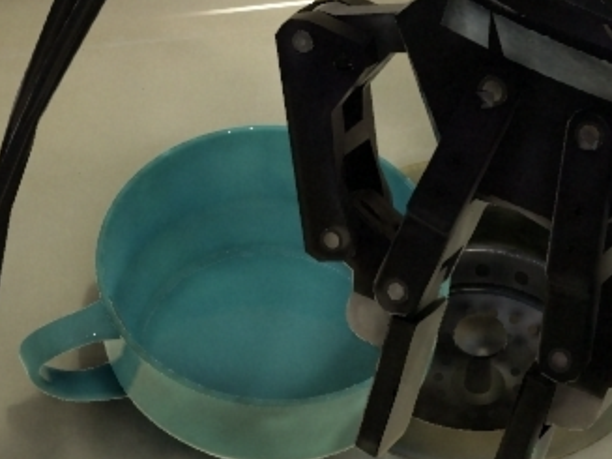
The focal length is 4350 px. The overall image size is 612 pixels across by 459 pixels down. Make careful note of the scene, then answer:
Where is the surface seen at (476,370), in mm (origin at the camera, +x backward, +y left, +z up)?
(-1324, -52, -43)

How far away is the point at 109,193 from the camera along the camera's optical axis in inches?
52.19

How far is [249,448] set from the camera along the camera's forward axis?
124.3 cm

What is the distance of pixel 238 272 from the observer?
130.6 centimetres

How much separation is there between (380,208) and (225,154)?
258 millimetres

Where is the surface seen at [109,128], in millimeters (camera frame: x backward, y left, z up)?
(-1339, 60, 31)

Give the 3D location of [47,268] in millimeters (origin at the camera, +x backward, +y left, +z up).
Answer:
(-1307, 77, -12)

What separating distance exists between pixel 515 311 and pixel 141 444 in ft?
0.47

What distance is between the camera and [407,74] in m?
1.35

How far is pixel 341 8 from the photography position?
102.2 cm

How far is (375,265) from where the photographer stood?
3.373 feet

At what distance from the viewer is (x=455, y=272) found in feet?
4.42

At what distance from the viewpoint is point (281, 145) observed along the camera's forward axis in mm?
1288

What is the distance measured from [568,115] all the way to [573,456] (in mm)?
294

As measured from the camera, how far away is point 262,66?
53.22 inches
